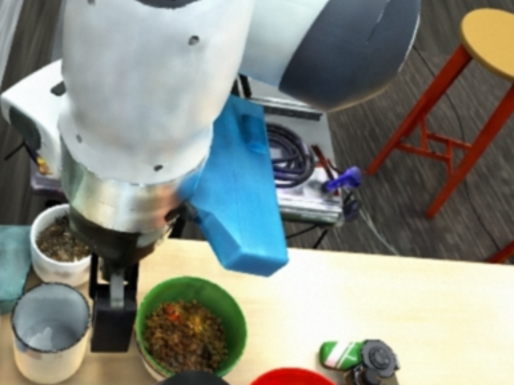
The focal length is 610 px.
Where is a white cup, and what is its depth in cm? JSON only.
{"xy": [48, 359], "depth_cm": 56.8}
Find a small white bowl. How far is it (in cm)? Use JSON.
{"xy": [63, 269], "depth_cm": 66.3}
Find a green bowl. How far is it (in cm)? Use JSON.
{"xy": [219, 308], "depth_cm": 69.1}
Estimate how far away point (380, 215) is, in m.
2.203
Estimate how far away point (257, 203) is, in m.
0.396
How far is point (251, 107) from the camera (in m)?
0.447
